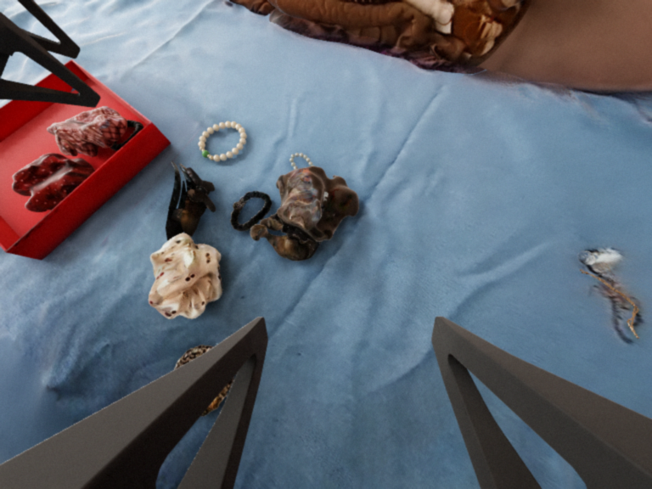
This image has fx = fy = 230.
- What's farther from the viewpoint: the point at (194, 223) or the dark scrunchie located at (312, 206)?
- That's the point at (194, 223).
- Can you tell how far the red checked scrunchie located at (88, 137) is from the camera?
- I'd say 12.4 inches.
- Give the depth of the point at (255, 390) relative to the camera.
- It's 3.6 inches away.
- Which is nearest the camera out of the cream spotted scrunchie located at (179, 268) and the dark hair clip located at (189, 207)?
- The cream spotted scrunchie, I think.
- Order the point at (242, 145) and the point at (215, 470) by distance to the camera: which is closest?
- That would be the point at (215, 470).
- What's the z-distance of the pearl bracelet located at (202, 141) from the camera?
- About 13.7 inches from the camera.
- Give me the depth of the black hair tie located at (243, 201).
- I'd say 12.0 inches.
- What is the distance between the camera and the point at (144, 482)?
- About 1.7 inches from the camera.
